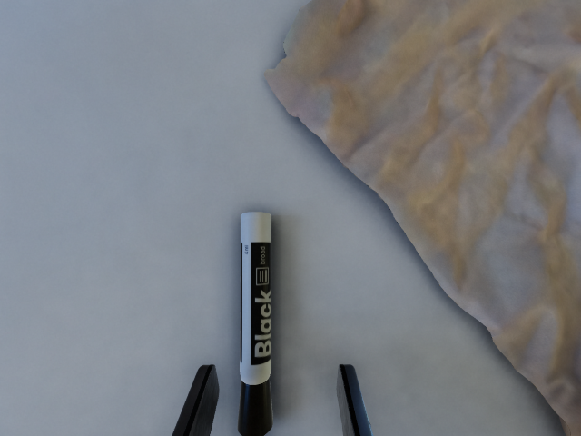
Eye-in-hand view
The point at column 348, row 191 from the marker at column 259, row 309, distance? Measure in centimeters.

9

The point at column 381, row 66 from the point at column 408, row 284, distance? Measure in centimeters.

15

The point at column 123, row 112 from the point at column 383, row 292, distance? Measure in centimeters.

21

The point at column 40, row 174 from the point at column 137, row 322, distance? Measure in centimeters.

12

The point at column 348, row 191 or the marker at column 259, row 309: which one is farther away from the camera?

point at column 348, row 191

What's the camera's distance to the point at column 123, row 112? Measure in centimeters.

16

